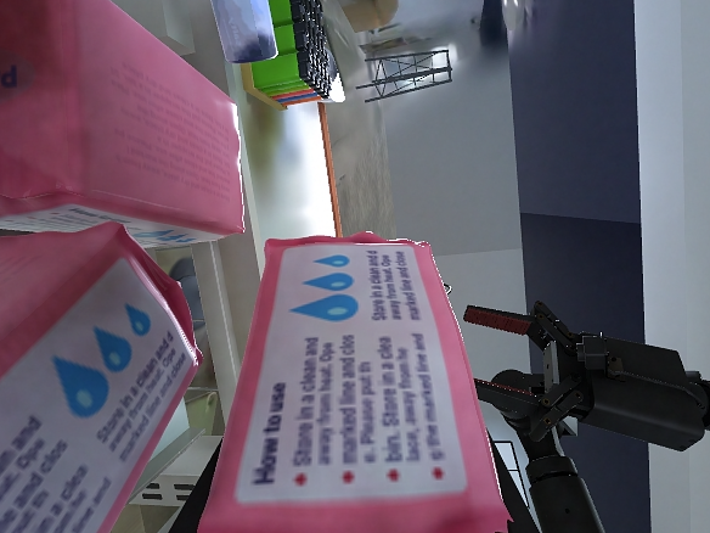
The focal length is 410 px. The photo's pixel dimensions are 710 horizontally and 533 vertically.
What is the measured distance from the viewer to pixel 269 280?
16.8 centimetres

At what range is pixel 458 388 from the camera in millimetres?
123

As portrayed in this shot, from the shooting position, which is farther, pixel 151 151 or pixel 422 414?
pixel 151 151

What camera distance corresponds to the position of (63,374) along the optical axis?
4.87 inches

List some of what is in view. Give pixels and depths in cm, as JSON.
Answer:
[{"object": "pink pad pack", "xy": [310, 432], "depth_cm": 11.1}, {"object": "green lighter", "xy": [285, 69], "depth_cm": 34.5}]

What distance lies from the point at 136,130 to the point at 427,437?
180mm

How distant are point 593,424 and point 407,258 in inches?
13.11

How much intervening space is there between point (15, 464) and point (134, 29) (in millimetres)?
186

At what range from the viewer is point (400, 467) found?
104mm

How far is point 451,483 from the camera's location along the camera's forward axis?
10.1 centimetres

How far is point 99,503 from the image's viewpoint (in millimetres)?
130

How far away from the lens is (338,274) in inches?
6.62

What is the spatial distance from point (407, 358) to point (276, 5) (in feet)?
1.094

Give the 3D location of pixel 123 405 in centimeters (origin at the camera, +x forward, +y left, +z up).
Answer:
(14.3, 8.0, -4.8)

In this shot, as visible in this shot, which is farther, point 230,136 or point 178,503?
point 178,503

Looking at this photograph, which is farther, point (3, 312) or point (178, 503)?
point (178, 503)

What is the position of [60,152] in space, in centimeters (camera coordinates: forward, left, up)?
(15.9, 11.3, 4.4)

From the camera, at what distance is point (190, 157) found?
22.3cm
